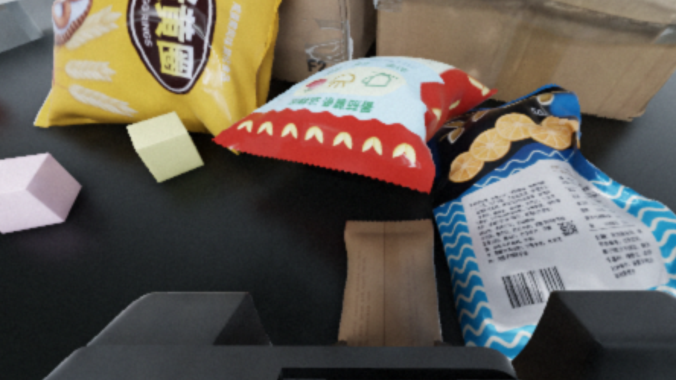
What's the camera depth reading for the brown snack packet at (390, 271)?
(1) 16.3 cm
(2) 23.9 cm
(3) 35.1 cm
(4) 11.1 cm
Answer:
1
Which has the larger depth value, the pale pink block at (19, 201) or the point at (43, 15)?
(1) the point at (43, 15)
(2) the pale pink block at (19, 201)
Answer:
1
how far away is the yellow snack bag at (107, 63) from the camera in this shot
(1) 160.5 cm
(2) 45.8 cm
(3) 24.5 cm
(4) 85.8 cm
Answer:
3
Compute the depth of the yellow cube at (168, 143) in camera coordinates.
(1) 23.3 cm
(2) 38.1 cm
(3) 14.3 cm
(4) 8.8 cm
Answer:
1
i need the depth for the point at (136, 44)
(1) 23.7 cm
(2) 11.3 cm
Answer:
1
